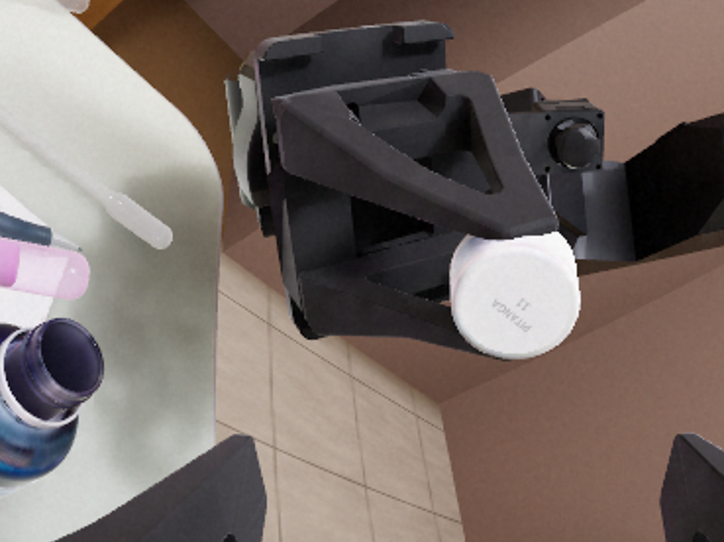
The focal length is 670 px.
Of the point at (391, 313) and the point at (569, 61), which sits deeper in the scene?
the point at (569, 61)
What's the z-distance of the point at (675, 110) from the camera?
169.0cm
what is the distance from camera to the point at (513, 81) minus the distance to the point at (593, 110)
135.2cm
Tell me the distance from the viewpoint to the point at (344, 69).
20.6cm
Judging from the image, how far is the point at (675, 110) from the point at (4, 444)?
188.3cm
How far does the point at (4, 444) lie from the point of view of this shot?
16.0cm
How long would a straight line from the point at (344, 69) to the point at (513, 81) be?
149.5cm
